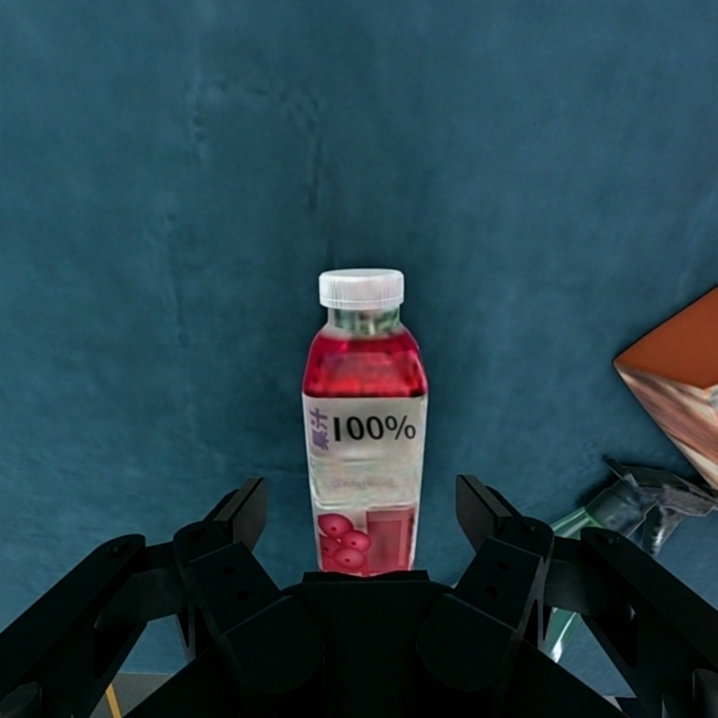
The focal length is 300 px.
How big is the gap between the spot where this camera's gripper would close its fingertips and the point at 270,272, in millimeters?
123

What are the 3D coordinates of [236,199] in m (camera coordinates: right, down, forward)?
(-0.062, -0.081, 0.151)

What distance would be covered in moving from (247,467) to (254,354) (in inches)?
3.46

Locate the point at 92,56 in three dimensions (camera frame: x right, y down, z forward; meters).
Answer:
(-0.116, -0.132, 0.130)

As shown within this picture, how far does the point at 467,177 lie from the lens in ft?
0.49

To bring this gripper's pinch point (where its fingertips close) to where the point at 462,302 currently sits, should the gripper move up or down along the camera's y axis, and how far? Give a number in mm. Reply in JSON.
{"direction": "up", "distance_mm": 95}

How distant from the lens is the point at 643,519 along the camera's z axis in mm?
200

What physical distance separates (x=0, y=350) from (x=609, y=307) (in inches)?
14.25

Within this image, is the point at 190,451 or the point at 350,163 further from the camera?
the point at 190,451

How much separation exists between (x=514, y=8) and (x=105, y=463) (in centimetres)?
34.1

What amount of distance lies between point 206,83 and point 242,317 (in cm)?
10.7

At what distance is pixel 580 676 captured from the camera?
1.070 ft

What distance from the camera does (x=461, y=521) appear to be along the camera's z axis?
0.13m

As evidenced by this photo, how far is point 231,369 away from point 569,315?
0.675 ft

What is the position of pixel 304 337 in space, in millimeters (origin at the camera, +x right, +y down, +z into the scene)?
(-32, -13, 179)

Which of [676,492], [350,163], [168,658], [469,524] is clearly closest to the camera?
[469,524]

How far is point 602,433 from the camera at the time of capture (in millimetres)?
207

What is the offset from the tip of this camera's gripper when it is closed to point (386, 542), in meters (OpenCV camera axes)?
(0.014, 0.038, 0.023)

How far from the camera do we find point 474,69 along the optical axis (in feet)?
0.44

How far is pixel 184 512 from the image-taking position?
0.752 feet

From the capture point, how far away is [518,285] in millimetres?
169

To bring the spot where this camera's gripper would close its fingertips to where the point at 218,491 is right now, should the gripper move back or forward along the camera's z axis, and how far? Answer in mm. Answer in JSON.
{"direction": "forward", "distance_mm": 81}

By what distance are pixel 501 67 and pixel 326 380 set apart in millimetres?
160

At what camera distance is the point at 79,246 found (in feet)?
0.52

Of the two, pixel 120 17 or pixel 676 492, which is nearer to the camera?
pixel 120 17

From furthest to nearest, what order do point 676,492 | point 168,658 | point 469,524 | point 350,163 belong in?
1. point 168,658
2. point 676,492
3. point 350,163
4. point 469,524

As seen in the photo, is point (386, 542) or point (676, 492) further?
point (676, 492)
